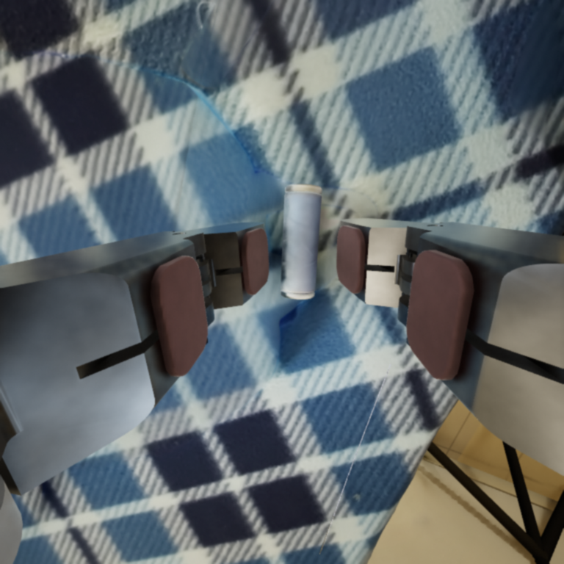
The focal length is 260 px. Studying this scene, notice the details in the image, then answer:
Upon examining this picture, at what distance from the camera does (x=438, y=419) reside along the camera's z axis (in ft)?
0.585

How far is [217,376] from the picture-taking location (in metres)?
0.183

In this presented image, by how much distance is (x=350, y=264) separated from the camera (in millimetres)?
119

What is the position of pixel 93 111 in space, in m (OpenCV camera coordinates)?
(-0.115, -0.103, 0.157)

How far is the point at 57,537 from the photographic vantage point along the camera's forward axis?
0.723ft

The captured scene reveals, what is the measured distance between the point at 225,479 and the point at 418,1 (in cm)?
32.8

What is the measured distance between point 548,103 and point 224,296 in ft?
0.661

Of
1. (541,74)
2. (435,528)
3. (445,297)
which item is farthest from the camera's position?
(435,528)

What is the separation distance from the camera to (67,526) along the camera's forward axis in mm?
217

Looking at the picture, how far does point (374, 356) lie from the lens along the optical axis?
0.173 metres

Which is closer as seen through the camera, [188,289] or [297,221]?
[188,289]

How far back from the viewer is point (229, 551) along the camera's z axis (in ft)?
0.691

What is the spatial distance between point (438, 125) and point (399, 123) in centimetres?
2.2

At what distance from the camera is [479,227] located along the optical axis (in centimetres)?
8.0

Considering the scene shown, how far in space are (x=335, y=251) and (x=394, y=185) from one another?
5.1 centimetres

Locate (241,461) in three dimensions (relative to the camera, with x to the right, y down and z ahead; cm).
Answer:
(-3.0, 13.5, 19.5)

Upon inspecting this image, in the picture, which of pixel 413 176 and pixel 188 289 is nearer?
pixel 188 289

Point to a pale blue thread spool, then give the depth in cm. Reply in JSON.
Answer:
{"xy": [298, 249], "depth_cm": 14.3}
